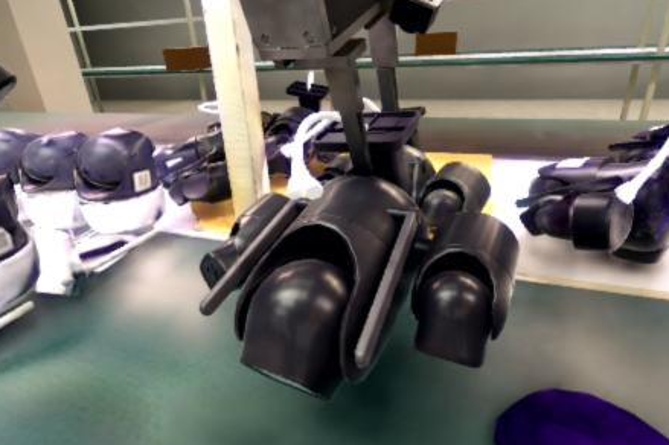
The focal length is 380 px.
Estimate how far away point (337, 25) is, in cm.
18.2
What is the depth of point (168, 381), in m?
0.315
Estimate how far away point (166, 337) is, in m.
0.362
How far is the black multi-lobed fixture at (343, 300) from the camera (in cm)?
24.0
